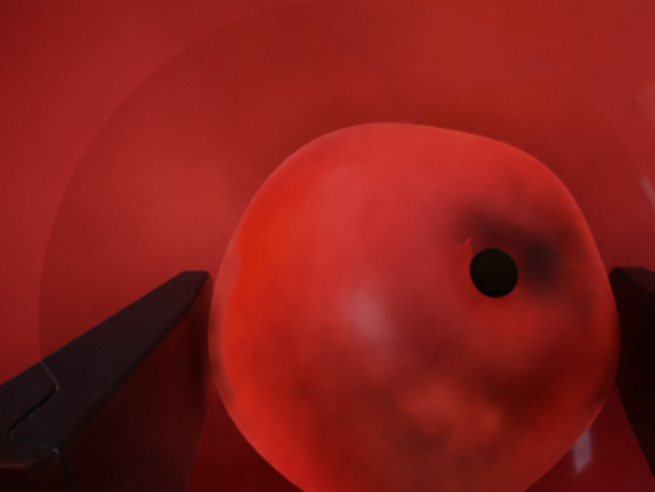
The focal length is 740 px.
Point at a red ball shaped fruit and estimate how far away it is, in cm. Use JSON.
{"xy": [388, 303], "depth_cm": 8.2}
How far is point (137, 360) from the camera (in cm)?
7.7
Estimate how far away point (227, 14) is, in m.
0.12
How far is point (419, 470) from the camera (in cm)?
8.6
